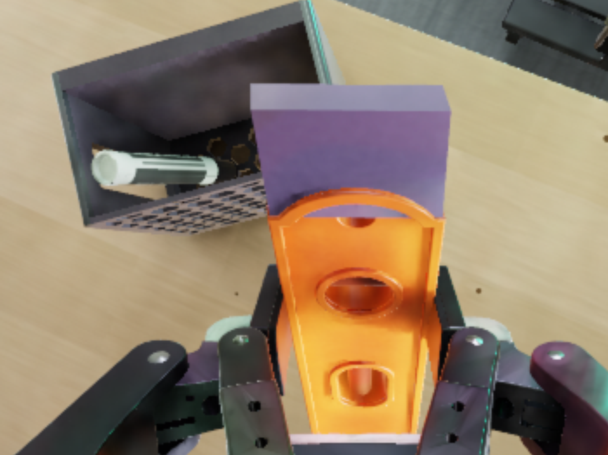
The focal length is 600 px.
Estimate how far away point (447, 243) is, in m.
0.411
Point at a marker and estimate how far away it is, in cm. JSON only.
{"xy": [139, 172], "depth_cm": 31.8}
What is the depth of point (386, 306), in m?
0.173
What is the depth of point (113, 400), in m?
0.127
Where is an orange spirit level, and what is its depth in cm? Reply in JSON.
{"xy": [346, 162], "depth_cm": 13.3}
